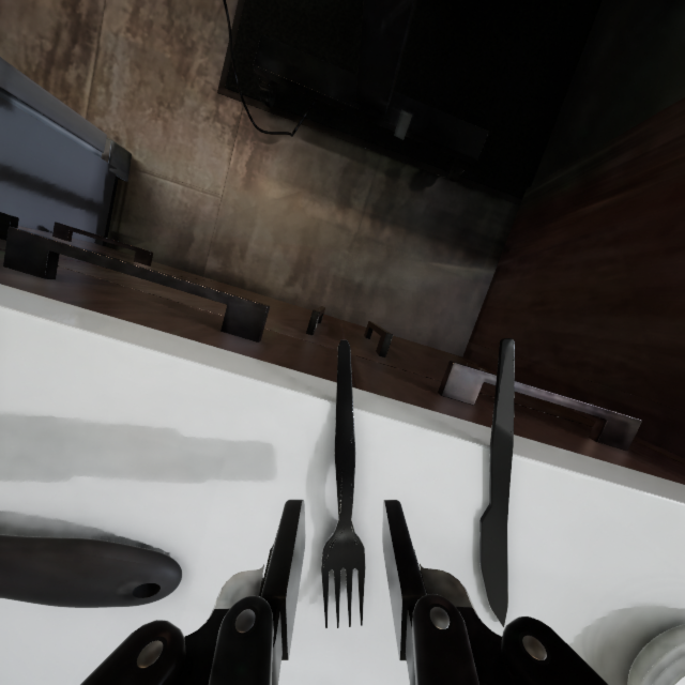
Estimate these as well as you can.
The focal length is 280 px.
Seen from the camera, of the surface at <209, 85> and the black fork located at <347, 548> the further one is the surface at <209, 85>.
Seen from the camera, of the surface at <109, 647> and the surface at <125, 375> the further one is the surface at <109, 647>.
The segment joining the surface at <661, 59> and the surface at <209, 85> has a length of 111.1 cm.
